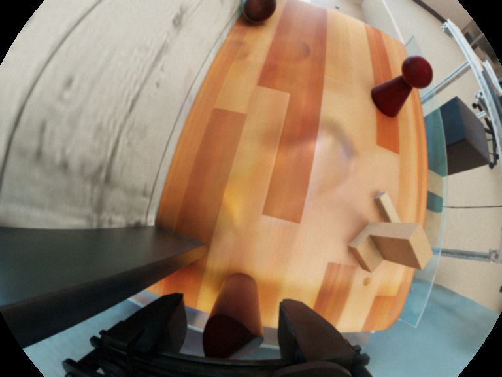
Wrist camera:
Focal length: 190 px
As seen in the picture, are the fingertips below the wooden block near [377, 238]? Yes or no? Yes.
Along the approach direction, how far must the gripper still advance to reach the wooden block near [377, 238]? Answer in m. 0.024m.
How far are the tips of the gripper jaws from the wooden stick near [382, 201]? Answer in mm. 138mm.
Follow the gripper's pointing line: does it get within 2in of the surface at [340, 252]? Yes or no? No.
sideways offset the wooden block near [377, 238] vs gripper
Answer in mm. Right by 99mm.
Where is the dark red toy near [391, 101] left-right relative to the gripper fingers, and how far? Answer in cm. Right by 14.3cm.
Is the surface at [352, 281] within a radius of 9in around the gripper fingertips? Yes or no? Yes.
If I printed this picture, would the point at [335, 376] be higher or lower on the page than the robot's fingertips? Lower.
